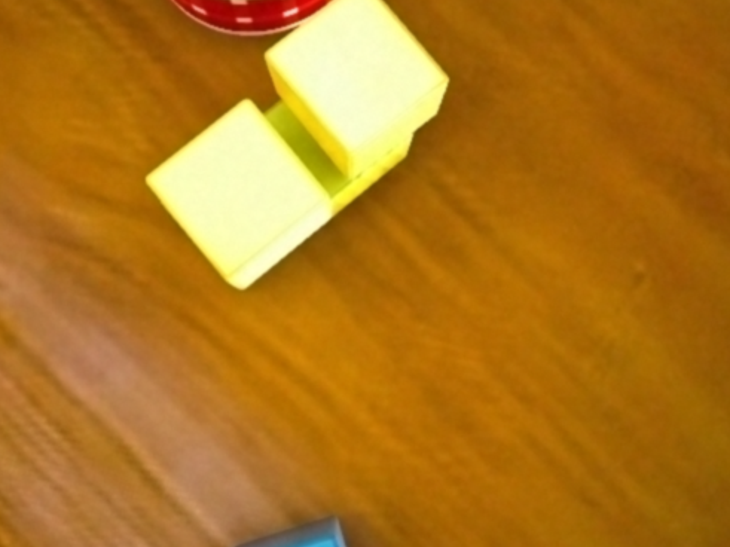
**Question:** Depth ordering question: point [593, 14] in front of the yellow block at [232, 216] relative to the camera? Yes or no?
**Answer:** no

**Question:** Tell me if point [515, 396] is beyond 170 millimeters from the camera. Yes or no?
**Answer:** yes

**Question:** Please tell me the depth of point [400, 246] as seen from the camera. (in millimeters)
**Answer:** 257 millimeters

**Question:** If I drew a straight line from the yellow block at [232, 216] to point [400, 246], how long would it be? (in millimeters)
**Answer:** 70 millimeters

